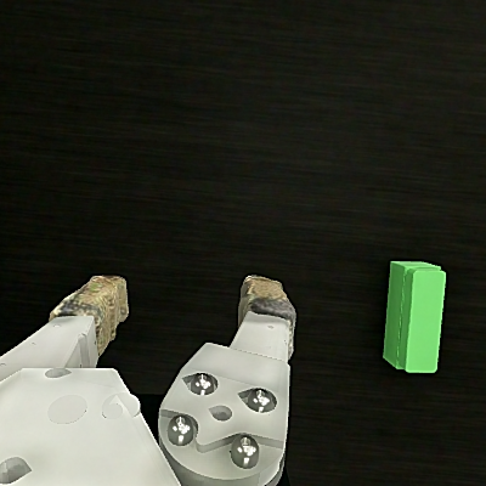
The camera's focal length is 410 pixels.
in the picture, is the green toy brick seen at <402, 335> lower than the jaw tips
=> yes
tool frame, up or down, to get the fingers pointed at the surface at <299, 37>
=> up
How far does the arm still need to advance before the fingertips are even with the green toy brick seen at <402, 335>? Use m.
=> 0.048 m
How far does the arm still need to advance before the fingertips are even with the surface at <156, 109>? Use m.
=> 0.096 m
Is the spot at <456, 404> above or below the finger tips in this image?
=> below
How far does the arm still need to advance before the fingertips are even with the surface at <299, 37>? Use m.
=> 0.107 m
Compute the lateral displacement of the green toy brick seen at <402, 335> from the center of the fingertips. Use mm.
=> right 120 mm
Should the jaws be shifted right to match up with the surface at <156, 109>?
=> no
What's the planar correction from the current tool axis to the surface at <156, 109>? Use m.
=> left 0.011 m; up 0.052 m
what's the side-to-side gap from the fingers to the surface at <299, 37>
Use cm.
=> right 6.4 cm
